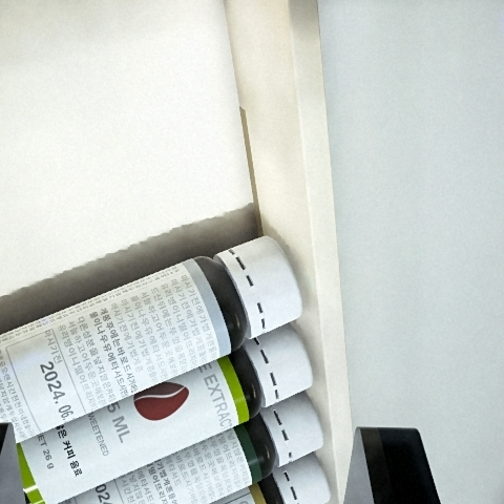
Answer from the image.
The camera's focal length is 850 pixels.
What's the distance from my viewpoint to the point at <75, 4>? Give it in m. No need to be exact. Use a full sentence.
From the viewpoint of this photo, the point at <75, 4> is 0.16 m away.

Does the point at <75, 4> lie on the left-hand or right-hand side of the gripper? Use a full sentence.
From the hand's current position, the point at <75, 4> is to the left.

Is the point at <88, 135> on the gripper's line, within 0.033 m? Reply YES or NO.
YES

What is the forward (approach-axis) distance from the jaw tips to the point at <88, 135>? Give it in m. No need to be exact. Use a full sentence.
The forward distance from the fingertips along the gripper's pointing direction to the point at <88, 135> is 0.09 m.

